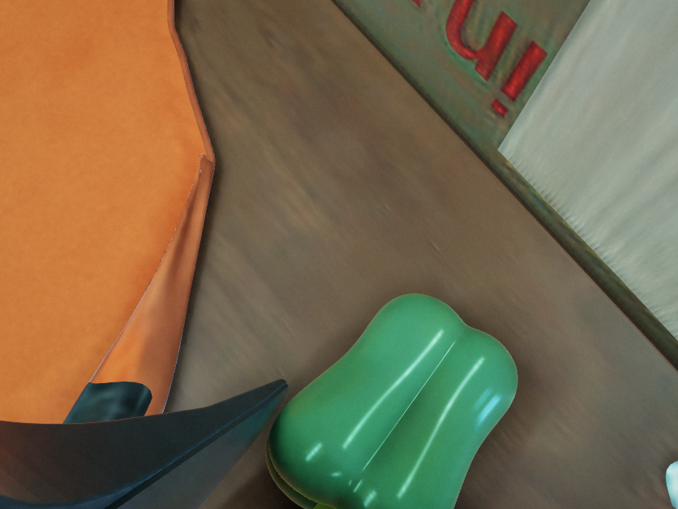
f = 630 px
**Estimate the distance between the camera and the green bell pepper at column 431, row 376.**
142 millimetres.

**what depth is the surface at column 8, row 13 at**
216 millimetres.

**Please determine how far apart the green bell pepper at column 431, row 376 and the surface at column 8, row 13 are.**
192 millimetres.

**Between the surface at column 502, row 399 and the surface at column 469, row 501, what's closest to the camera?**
The surface at column 502, row 399.

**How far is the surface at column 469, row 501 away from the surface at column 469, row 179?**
94 millimetres.

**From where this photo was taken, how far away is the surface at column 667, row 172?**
150 millimetres.

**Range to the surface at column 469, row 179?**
199 millimetres.

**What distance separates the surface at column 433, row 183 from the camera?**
198 millimetres.

